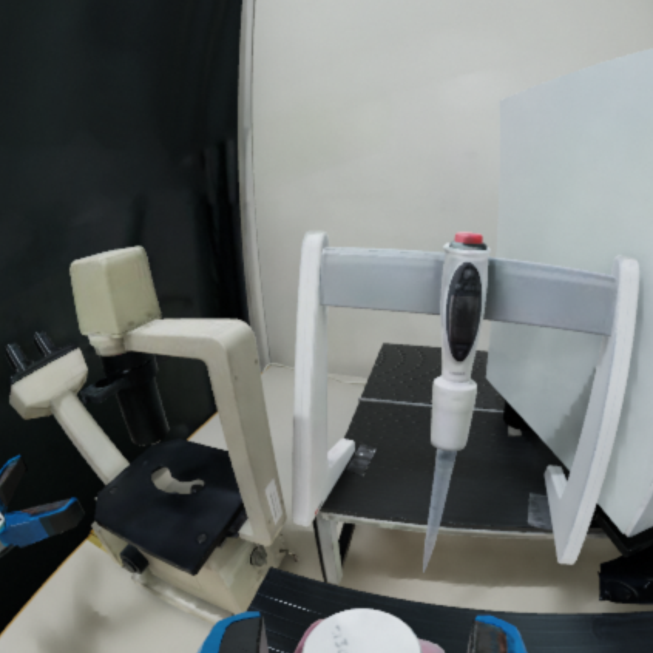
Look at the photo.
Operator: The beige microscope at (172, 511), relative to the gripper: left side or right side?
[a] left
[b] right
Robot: [a]
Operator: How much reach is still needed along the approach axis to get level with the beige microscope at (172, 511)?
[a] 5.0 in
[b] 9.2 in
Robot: [b]
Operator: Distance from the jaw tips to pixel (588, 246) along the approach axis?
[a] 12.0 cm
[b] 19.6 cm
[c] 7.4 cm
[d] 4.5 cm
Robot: [b]
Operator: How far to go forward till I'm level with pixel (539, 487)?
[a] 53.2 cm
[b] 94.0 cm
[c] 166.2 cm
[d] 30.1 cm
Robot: [d]
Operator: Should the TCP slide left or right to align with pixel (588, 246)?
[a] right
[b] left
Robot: [a]
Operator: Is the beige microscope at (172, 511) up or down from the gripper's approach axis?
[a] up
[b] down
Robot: [b]
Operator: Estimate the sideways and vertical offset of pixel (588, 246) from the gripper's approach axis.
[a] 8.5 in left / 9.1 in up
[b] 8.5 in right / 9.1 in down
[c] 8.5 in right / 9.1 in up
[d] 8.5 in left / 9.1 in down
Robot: [c]
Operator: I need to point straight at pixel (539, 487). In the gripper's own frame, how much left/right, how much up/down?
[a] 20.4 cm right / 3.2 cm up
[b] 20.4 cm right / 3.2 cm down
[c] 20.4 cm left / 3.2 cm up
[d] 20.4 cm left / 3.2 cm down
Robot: [b]
